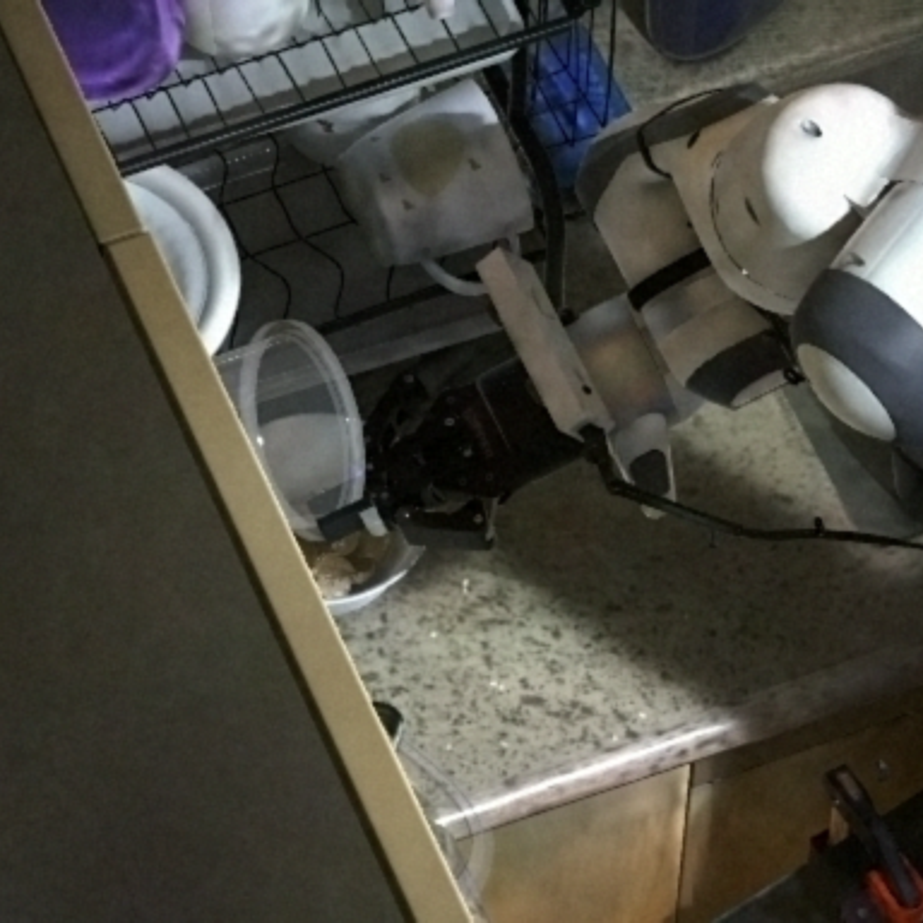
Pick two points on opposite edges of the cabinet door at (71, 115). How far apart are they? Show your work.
Physical size ≈ 1.7 cm
Edges: (43, 128), (88, 108)
Apparent size = √((88 - 43)² + (128 - 108)²) = 49 px
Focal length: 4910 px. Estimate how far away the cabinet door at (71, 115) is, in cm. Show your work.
Distance = focal length × physical size / apparent size = 4910 × 1.7 / 49 = 170.3 cm
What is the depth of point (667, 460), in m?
2.999
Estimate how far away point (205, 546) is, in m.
1.573
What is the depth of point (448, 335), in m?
3.231
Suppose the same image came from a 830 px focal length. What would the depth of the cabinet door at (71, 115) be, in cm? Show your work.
Distance = focal length × physical size / apparent size = 830 × 1.7 / 49 = 28.8 cm
